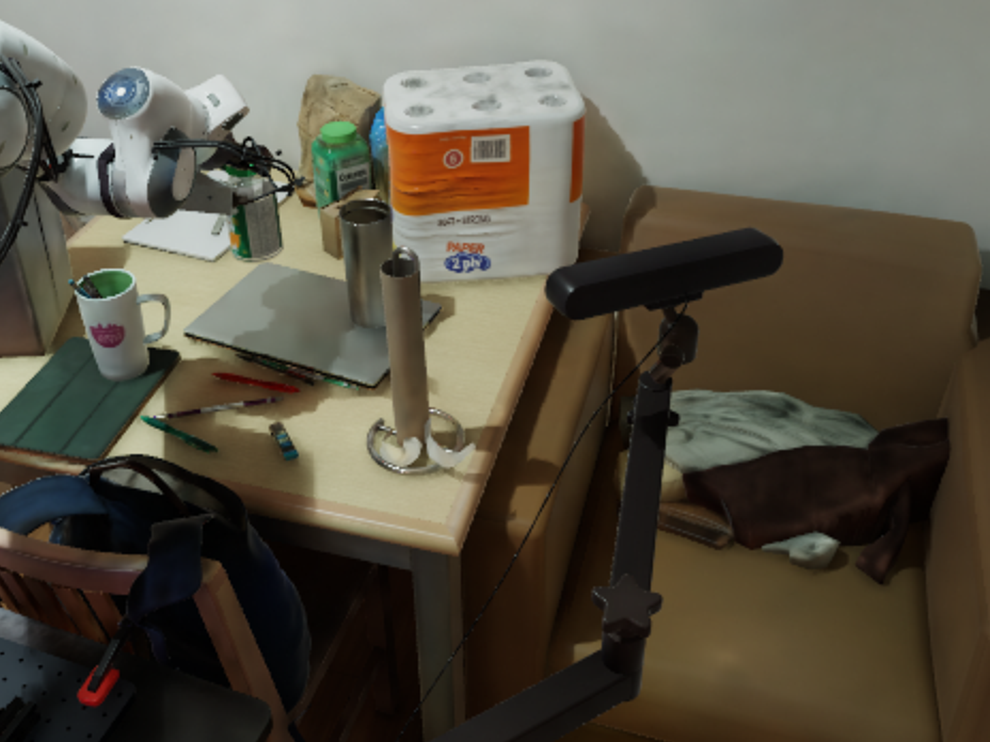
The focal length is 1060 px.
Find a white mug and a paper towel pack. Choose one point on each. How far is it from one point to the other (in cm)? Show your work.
White mug: at (122, 350), depth ≈ 154.9 cm
Paper towel pack: at (466, 148), depth ≈ 167.4 cm
Gap in the image plane ≈ 59.0 cm
Depth gap = 167.4 - 154.9 = 12.5 cm
Distance = sqrt(gap in the image plane^2 + depth gap^2) = sqrt(59.0^2 + 12.5^2) = 60.3 cm
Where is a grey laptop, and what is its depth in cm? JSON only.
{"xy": [274, 325], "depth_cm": 167.6}
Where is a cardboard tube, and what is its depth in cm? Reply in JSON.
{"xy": [402, 382], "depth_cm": 137.5}
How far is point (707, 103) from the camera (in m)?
1.860
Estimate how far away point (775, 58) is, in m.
1.785
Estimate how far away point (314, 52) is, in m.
2.032
